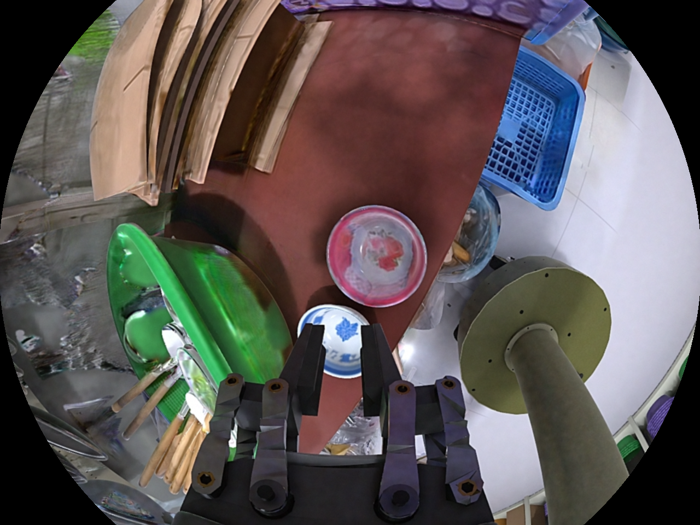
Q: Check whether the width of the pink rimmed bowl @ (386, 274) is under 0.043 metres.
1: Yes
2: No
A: 2
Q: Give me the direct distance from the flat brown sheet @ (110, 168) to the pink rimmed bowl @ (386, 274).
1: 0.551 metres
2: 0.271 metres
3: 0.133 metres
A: 2
